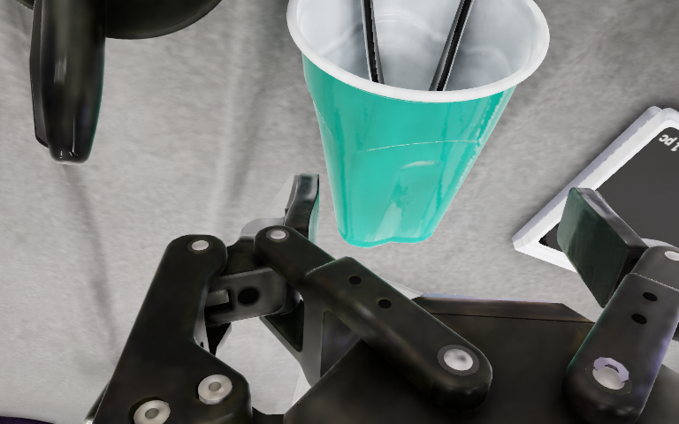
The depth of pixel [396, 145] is 17.6 cm.
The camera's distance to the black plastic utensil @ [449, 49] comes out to 21.3 cm.
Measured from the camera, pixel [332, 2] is 20.7 cm away.
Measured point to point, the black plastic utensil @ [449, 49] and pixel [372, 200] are 7.6 cm apart.
